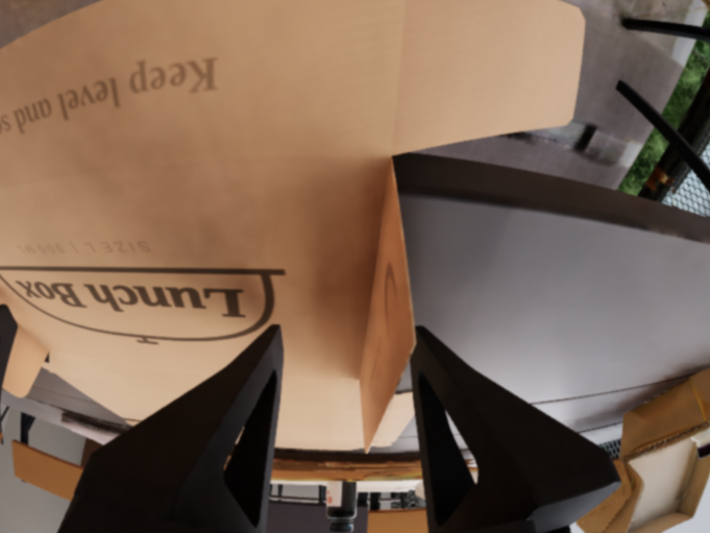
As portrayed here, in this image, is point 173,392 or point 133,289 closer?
point 133,289

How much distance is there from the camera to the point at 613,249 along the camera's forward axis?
9.4 centimetres

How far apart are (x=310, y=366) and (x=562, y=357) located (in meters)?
0.129

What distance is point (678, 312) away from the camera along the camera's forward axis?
0.131 metres

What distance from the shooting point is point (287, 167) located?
0.235ft

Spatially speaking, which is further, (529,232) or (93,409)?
(93,409)

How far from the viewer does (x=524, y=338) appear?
0.139 metres

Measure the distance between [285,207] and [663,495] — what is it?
57.8cm

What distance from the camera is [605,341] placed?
14.8 cm

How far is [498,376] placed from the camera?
172mm

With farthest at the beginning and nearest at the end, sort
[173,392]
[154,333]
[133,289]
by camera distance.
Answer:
1. [173,392]
2. [154,333]
3. [133,289]

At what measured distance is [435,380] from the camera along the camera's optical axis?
8.7 centimetres

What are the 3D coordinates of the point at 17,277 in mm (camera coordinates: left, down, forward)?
(144, 4, 100)

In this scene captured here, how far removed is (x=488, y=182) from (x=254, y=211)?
0.199 ft

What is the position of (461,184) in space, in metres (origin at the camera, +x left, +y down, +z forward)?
(-0.027, -0.021, 0.085)

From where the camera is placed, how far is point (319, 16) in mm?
47

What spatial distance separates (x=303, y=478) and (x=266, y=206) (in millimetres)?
346
